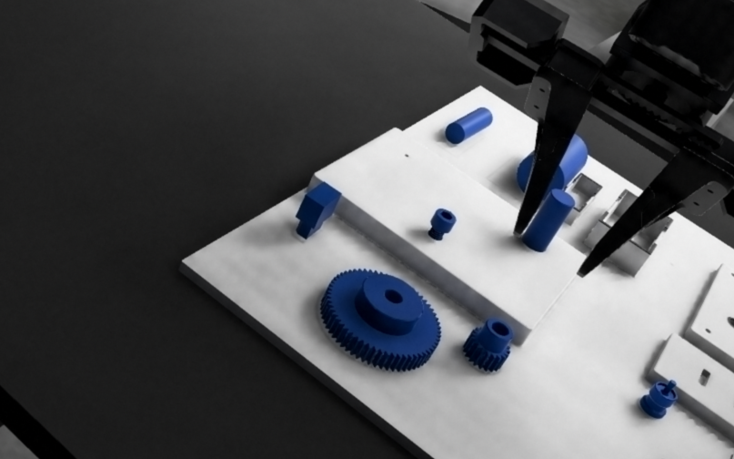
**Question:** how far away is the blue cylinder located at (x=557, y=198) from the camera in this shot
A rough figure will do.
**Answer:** Around 57cm

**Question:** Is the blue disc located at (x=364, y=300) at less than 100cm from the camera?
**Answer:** Yes

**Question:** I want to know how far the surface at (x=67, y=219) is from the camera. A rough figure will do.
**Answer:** Around 47cm

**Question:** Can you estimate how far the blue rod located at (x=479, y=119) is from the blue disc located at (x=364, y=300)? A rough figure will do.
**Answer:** Around 26cm

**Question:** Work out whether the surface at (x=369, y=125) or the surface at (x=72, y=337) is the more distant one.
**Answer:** The surface at (x=369, y=125)

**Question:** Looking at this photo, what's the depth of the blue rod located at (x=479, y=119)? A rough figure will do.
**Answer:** Around 70cm

